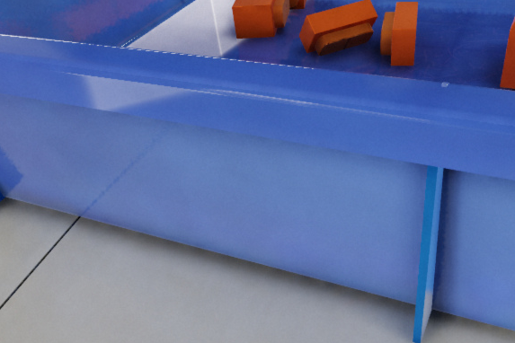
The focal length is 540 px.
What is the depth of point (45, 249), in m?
0.171
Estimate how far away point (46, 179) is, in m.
0.172
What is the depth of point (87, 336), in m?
0.142
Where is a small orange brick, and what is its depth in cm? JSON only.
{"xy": [404, 32], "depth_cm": 22.0}
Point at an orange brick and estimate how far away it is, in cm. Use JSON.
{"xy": [257, 9], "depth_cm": 25.9}
